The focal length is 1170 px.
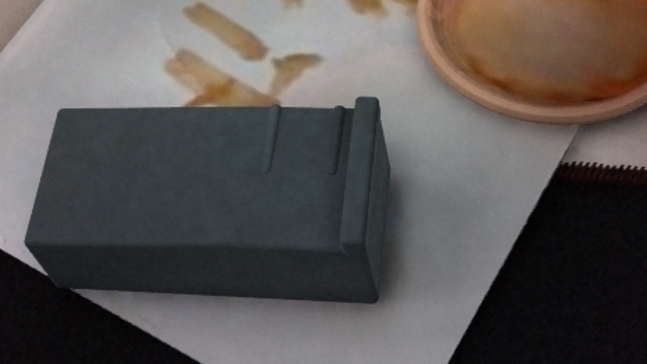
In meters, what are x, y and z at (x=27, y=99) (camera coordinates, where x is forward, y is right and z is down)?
(0.481, -0.123, -0.034)

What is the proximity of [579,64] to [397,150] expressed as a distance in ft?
0.261

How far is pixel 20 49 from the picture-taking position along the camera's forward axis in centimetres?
49.2

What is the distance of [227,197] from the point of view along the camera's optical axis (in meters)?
0.398

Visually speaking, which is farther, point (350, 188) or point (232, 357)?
point (232, 357)

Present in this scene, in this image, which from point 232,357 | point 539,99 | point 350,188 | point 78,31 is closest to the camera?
point 350,188

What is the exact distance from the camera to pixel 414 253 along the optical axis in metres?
0.424

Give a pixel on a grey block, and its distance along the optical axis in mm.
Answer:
(282, 218), 391 mm

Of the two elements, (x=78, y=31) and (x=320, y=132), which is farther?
(x=78, y=31)

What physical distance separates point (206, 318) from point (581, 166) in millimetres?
150

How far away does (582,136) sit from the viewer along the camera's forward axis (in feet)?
1.455

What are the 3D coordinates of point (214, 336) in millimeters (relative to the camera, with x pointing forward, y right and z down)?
(417, -39, 55)

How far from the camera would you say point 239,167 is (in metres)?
0.403

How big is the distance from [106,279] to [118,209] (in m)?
0.033

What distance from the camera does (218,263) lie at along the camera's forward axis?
1.312 feet

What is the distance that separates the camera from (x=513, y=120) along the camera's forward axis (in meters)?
0.447

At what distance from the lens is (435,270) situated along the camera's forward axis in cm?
41.9
